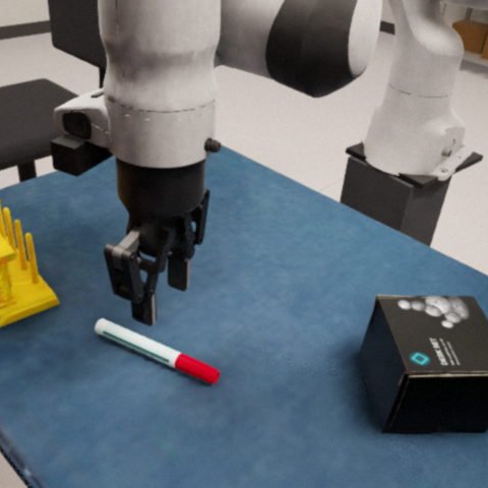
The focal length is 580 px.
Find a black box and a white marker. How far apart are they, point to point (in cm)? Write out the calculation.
Black box: at (466, 368), depth ≈ 52.2 cm
White marker: at (150, 345), depth ≈ 61.4 cm
Offset in the image plane ≈ 29.7 cm
Depth offset = 61.4 - 52.2 = 9.2 cm
Straight-line distance = sqrt(offset in the image plane^2 + depth offset^2) = sqrt(29.7^2 + 9.2^2) = 31.1 cm
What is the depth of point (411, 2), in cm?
90.3
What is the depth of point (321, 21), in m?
0.404
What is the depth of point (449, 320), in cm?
57.3
